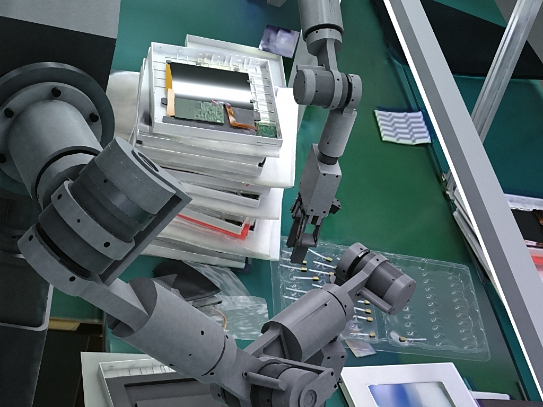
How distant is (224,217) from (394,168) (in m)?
0.725

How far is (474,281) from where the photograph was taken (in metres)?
2.739

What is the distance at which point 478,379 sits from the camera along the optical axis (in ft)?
8.081

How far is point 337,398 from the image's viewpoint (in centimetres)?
231.2

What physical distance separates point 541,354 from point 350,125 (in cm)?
69.1

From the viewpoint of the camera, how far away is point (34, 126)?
1.344 m

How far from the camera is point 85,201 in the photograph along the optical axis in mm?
1219

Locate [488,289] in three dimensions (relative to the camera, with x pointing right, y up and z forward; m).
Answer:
(0.483, -0.192, 2.716)

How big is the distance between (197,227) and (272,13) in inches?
51.45

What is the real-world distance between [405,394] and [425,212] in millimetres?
701

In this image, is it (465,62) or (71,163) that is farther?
(465,62)

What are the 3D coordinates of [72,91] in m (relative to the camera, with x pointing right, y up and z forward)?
(-0.227, 0.128, 1.394)

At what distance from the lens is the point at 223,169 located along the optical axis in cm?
235.6

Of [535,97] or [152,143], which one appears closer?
[152,143]

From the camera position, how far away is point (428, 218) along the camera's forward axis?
290.1cm

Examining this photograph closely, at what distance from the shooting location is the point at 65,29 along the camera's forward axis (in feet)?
4.706

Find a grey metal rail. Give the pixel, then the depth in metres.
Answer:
(501, 71), 2.816 metres

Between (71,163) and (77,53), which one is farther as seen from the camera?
(77,53)
